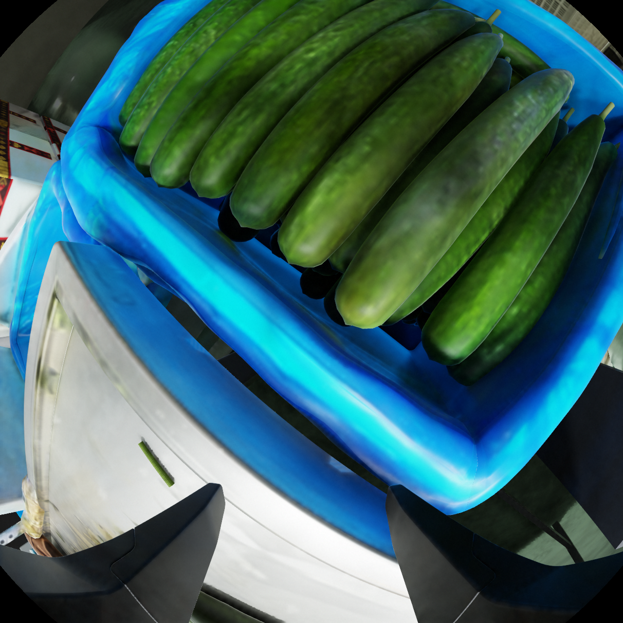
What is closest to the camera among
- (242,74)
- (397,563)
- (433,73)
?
(397,563)

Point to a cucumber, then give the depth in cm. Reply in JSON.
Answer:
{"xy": [460, 177], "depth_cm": 10.6}

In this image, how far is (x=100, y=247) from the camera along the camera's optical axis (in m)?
0.14

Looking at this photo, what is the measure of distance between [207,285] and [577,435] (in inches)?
15.26

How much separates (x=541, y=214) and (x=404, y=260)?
3.99 inches

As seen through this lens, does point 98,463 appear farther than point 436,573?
Yes

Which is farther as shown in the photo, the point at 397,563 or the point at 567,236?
the point at 567,236

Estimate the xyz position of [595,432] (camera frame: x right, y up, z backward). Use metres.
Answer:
(0.300, -0.128, -0.160)

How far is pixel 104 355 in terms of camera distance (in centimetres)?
10.0

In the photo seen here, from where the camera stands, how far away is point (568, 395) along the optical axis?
0.307 ft

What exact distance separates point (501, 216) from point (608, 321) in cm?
9.1

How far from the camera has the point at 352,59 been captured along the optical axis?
0.11m

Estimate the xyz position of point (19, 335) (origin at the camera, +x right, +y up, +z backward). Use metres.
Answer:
(-0.616, -0.050, -0.349)

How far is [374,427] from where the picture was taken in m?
0.12

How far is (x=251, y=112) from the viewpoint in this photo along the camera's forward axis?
12.6 centimetres

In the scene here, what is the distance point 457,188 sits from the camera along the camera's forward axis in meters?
0.11

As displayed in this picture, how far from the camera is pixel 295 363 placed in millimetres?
121

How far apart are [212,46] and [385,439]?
0.28m
